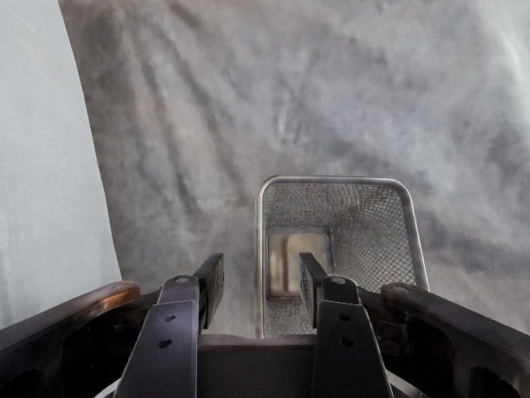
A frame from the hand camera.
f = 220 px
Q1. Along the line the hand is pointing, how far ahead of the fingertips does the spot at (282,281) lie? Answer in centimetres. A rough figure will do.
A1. 8cm

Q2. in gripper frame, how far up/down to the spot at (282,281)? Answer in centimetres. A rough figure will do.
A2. 4cm down

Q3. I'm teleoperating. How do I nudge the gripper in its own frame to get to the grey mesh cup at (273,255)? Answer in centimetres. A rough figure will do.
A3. 1cm to the right, 2cm down and 9cm forward

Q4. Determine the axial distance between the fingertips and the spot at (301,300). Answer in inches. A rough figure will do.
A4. 3in

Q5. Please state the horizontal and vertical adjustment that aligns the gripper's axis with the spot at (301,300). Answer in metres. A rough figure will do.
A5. 0.04m to the right and 0.06m down

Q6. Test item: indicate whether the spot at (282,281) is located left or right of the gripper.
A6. right

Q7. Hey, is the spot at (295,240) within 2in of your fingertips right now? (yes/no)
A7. no

